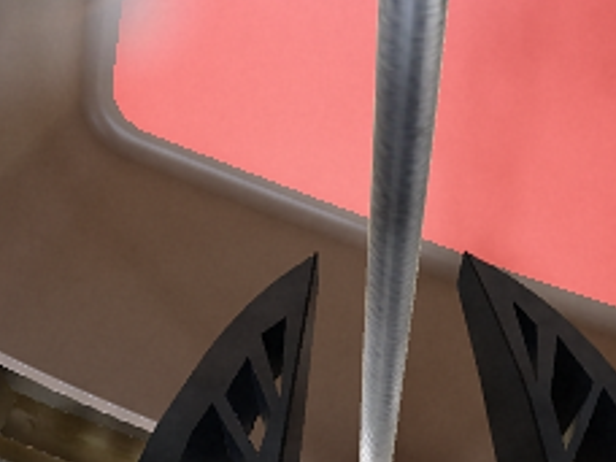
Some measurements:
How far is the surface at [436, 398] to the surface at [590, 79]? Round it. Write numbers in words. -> Eighteen centimetres.
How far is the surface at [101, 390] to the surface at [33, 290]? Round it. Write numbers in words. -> Six centimetres.
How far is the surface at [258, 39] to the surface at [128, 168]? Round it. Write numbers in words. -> Twelve centimetres.
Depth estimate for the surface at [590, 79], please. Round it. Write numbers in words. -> Twenty-eight centimetres.
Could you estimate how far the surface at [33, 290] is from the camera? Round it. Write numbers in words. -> Thirty-two centimetres.
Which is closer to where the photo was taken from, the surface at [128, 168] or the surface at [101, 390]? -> The surface at [101, 390].
